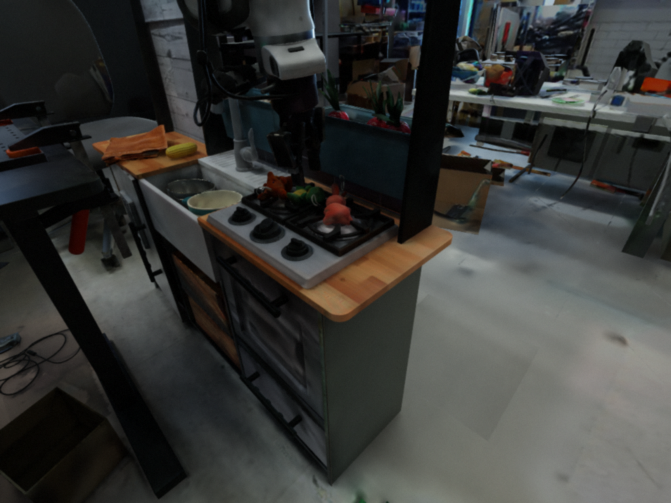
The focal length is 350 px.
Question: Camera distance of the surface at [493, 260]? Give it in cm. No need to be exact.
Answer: 153

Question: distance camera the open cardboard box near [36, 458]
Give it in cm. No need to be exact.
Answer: 86

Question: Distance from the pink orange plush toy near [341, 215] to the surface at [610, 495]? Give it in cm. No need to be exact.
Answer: 86

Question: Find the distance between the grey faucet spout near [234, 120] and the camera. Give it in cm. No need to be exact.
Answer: 83

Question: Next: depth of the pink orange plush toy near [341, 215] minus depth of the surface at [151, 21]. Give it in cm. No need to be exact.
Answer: -44

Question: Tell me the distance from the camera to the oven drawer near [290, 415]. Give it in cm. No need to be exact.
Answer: 82

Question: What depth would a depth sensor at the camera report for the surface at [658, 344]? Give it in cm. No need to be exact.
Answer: 113

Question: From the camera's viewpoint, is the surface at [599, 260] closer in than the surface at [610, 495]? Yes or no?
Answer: No

